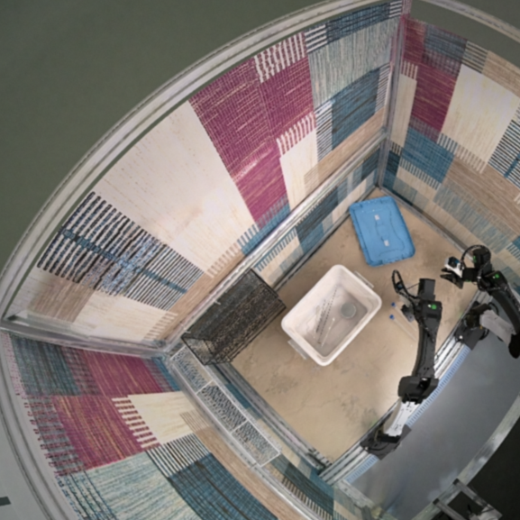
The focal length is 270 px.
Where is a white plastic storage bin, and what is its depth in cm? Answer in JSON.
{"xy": [347, 289], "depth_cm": 110.5}
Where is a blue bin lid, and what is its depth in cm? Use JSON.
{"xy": [383, 232], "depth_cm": 116.0}
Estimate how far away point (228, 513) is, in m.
0.393
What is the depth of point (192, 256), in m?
0.640
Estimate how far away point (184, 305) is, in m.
0.771
